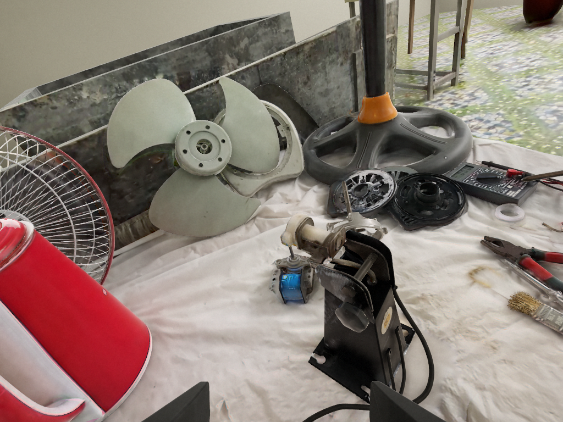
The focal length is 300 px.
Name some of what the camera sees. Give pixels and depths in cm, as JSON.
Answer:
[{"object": "black multimeter", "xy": [469, 173], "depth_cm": 57.3}, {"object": "grey plastic fan housing", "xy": [284, 171], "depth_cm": 72.1}, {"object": "fan guard", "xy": [109, 220], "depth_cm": 54.3}, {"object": "black round motor cover", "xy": [440, 200], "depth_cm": 53.9}, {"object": "grey fan blade", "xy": [245, 121], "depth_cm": 67.6}]

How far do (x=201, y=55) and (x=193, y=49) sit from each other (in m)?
0.036

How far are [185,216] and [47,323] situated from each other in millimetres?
323

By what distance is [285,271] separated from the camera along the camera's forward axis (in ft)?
1.596

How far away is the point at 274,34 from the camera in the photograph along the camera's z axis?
51.86 inches

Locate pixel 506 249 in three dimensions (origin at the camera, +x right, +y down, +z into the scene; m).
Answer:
(0.322, 0.055, 0.433)

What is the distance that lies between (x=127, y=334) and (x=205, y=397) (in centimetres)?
38.7

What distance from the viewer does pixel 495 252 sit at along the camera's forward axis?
0.441 meters

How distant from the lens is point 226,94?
659 mm

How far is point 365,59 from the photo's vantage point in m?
0.665

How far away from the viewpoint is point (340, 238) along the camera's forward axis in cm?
28.8

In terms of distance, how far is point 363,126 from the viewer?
0.730 metres

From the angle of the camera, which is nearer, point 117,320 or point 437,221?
point 117,320

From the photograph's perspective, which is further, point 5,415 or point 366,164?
point 366,164

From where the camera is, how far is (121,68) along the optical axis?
3.546 ft

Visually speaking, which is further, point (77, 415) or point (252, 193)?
point (252, 193)

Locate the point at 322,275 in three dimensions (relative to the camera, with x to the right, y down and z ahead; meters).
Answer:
(0.040, 0.062, 0.292)

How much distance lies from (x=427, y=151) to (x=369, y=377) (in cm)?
50.4
